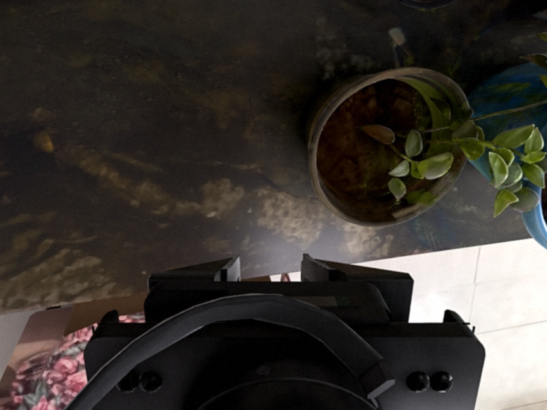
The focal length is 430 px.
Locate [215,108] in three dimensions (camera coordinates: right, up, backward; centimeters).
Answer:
(-4.5, 7.5, -33.5)

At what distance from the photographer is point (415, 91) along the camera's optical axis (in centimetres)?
32.2

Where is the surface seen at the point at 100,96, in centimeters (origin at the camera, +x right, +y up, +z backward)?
(-12.7, 8.0, -31.5)

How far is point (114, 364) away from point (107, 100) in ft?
0.899

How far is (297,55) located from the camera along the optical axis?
330mm

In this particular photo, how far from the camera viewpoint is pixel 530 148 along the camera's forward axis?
0.818ft

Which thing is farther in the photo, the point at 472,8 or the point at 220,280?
the point at 472,8

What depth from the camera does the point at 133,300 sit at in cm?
116.5

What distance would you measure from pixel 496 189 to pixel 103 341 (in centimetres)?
40.5

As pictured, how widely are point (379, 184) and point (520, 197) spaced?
10.6 centimetres

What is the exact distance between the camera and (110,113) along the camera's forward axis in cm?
32.1

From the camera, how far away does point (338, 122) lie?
32.1 cm

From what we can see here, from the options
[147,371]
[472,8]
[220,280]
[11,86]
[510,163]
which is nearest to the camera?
[147,371]

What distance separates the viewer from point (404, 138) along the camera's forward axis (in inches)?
13.14

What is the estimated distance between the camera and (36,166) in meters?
0.327

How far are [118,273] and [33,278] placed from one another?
0.236 ft

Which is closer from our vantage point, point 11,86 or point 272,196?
point 11,86
